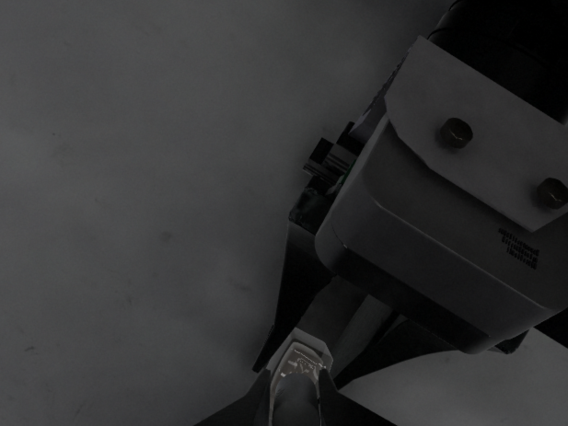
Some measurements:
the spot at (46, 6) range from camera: 26.0cm
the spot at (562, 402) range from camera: 25.0cm
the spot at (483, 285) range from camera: 9.0cm
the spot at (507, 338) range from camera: 9.8cm
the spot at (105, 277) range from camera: 25.4cm
